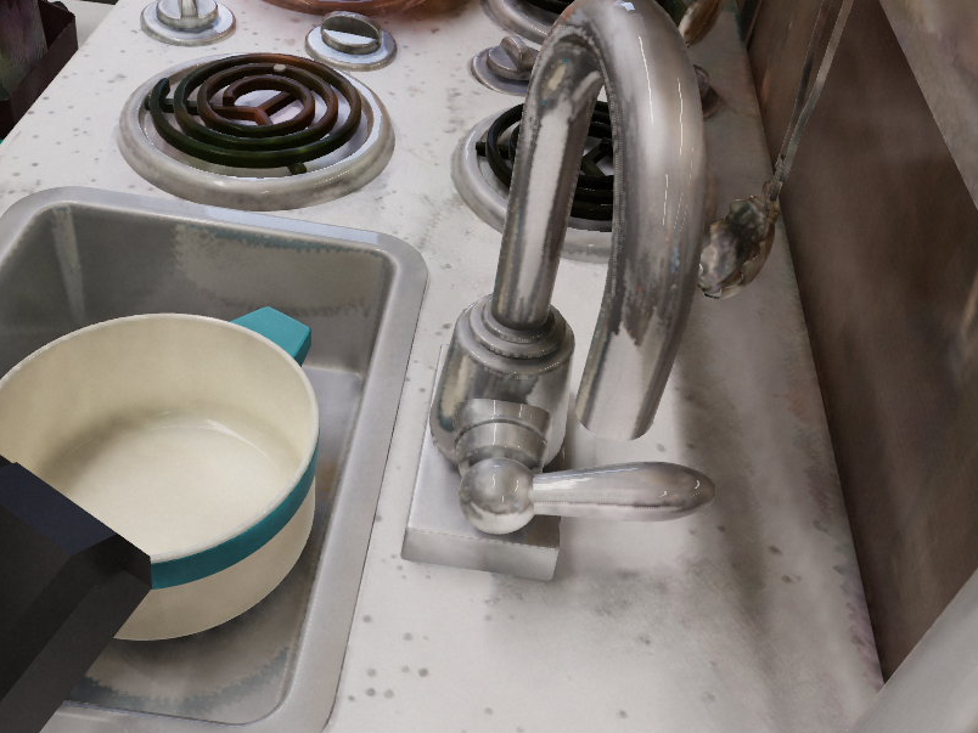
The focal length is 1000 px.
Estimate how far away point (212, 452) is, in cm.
43.4
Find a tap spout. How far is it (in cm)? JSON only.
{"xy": [586, 45], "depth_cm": 21.3}
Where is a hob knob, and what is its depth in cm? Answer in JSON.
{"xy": [369, 34], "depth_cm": 56.7}
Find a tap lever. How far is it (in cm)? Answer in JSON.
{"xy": [661, 488], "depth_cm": 29.3}
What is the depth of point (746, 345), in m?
0.431
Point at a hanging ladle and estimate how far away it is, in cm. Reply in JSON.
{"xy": [748, 254], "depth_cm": 35.0}
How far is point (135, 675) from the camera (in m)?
0.362
